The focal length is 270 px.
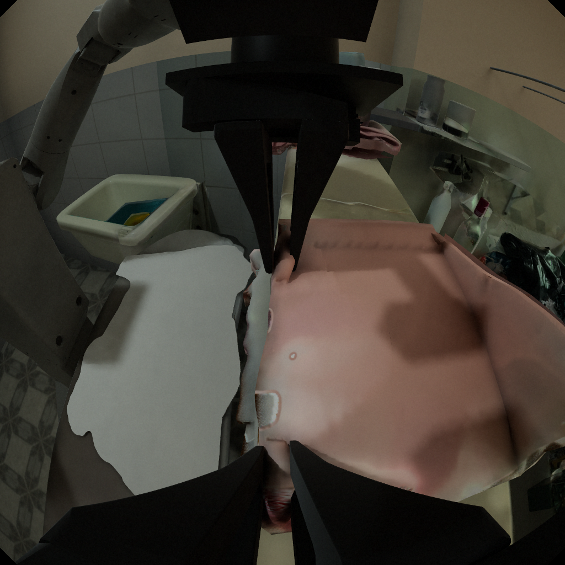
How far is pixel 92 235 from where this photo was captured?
85.0 cm

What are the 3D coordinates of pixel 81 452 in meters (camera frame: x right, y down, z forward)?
(-0.378, 0.319, 0.328)

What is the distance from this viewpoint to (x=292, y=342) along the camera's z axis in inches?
4.38

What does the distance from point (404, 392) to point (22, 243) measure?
0.616 metres

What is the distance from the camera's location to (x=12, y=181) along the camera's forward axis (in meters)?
0.283

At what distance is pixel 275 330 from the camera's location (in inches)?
4.61

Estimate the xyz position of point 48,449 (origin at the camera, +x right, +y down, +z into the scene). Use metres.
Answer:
(-1.369, 0.981, 0.908)

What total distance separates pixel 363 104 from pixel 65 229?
1.268 meters

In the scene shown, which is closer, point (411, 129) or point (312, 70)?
point (312, 70)

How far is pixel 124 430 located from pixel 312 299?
0.468 meters

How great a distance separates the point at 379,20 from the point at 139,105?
0.995m

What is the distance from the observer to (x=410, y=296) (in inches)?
5.04

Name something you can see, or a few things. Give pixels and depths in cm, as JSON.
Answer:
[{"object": "ironing board cover", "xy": [97, 476], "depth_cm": 30.5}]

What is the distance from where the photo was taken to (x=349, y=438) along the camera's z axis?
0.278 feet

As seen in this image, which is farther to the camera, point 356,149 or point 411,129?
point 411,129

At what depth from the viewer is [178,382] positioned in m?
0.455

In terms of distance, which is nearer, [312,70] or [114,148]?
[312,70]

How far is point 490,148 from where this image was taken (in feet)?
1.754
